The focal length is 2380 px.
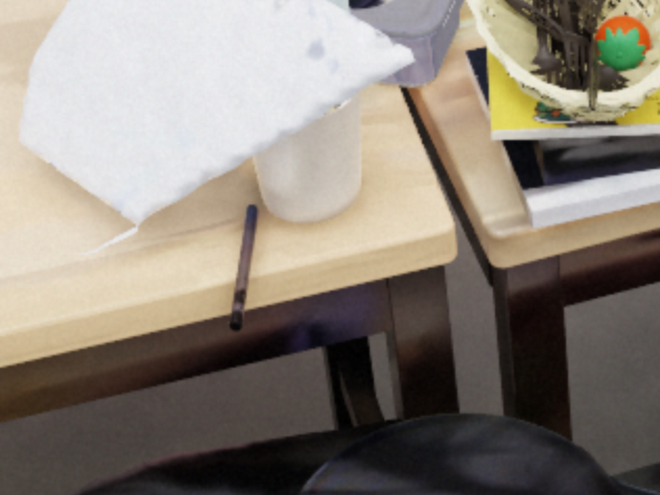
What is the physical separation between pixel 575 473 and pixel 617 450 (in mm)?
1088

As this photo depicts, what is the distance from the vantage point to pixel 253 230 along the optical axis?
192.9 cm

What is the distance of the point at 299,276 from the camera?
6.302 ft

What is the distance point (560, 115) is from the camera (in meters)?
1.905

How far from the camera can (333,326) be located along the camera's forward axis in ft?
6.514

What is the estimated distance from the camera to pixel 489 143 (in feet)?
6.554

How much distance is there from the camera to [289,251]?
192.3 centimetres

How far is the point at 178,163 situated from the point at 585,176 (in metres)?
0.328

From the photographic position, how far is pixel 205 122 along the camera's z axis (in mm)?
1867

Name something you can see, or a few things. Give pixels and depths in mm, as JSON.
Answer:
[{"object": "white sheet", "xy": [166, 122], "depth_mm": 1896}]

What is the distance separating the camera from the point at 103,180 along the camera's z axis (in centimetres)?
193.6

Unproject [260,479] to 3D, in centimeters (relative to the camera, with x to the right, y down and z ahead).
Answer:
(-6.0, 19.8, 204.6)

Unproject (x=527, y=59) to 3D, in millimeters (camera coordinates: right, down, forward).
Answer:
(161, -153, 1931)
